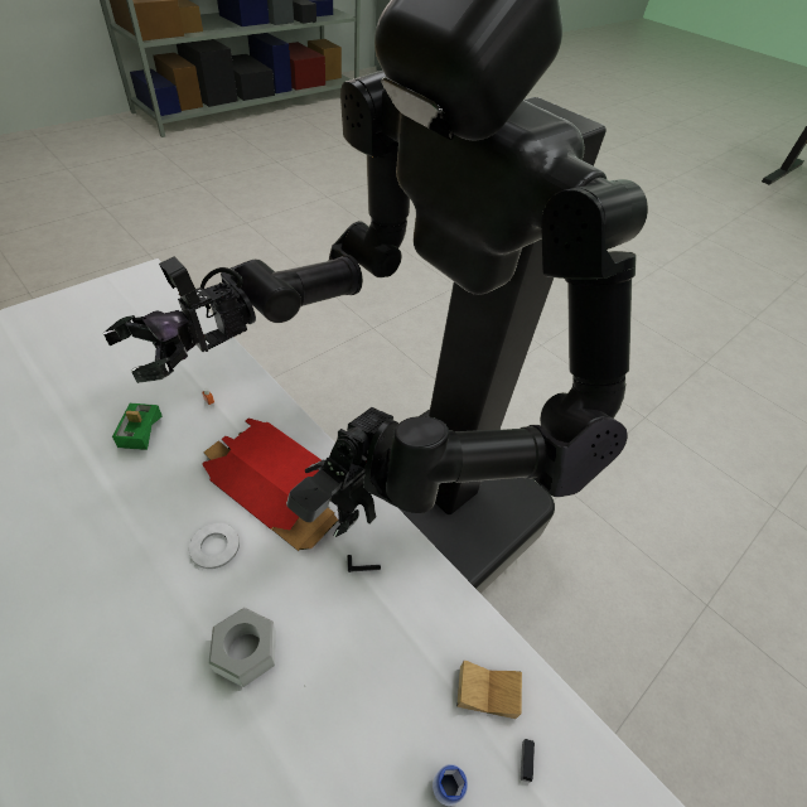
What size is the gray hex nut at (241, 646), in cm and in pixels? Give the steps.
Real size ≈ 10.2 cm
Edge pixels: (211, 631), (274, 662)
Apparent size = sqrt((274 - 211)^2 + (662 - 631)^2) = 70 px
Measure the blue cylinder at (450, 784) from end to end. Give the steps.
Real size ≈ 5.1 cm
Edge pixels: (436, 799), (463, 771)
Apparent size = sqrt((463 - 436)^2 + (799 - 771)^2) = 39 px
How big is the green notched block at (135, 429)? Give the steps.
Real size ≈ 9.5 cm
Edge pixels: (127, 448), (147, 404)
Apparent size = sqrt((147 - 127)^2 + (448 - 404)^2) = 48 px
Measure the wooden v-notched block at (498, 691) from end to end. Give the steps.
Real size ≈ 9.2 cm
Edge pixels: (459, 683), (521, 696)
Apparent size = sqrt((521 - 459)^2 + (696 - 683)^2) = 63 px
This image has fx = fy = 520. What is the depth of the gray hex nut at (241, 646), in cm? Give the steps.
Depth = focal length * real size / apparent size = 520 * 10.2 / 70 = 75.8 cm
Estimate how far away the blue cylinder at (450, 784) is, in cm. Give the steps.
Depth = focal length * real size / apparent size = 520 * 5.1 / 39 = 68.0 cm
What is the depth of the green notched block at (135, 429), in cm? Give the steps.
Depth = focal length * real size / apparent size = 520 * 9.5 / 48 = 102.9 cm
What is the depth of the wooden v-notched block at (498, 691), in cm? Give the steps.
Depth = focal length * real size / apparent size = 520 * 9.2 / 63 = 75.9 cm
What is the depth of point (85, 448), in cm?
100.9
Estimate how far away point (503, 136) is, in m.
0.700
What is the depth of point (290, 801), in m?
0.680
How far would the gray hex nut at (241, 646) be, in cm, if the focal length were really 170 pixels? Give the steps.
Depth = focal length * real size / apparent size = 170 * 10.2 / 70 = 24.8 cm
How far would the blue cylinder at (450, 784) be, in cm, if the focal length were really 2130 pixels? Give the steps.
Depth = focal length * real size / apparent size = 2130 * 5.1 / 39 = 278.5 cm
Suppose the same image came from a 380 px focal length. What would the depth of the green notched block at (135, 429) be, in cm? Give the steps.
Depth = focal length * real size / apparent size = 380 * 9.5 / 48 = 75.2 cm
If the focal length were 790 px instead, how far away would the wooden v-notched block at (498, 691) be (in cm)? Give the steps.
Depth = focal length * real size / apparent size = 790 * 9.2 / 63 = 115.4 cm
